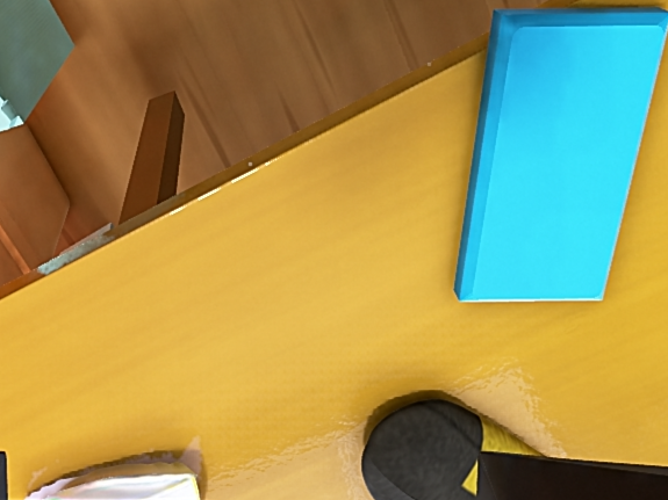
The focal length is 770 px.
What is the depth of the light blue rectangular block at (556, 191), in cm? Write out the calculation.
Physical size ≈ 12.8 cm
Opposite edges: (541, 300), (582, 8)
Size in the image = sqrt((582 - 541)^2 + (300 - 8)^2) = 295 px
Distance from the camera = focal length * physical size / size in the image = 770 * 12.8 / 295 = 33.4 cm
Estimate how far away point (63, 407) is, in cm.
39.0
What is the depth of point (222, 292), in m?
0.36
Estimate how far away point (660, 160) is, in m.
0.33
